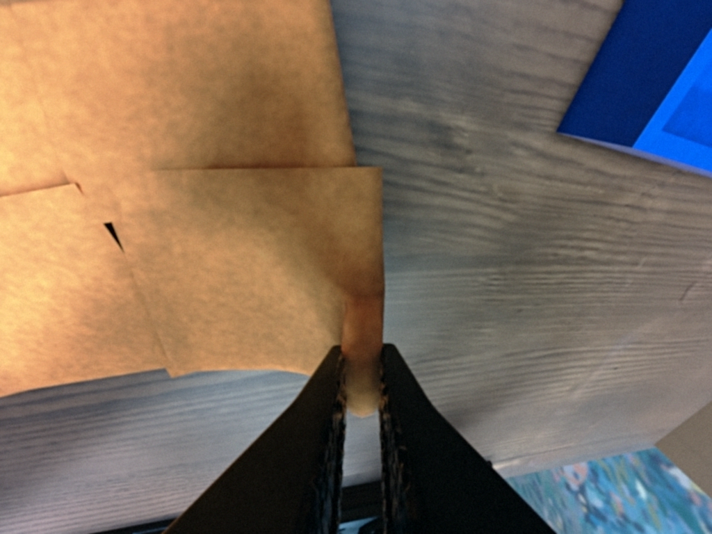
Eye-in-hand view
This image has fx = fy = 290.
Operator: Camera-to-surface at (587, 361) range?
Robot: ~0.285 m.
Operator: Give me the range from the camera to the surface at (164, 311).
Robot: ~0.107 m.
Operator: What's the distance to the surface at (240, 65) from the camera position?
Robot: ~0.083 m.
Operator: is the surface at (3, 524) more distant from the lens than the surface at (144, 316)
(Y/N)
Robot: Y.
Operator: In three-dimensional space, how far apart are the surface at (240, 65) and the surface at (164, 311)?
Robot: ~0.086 m.
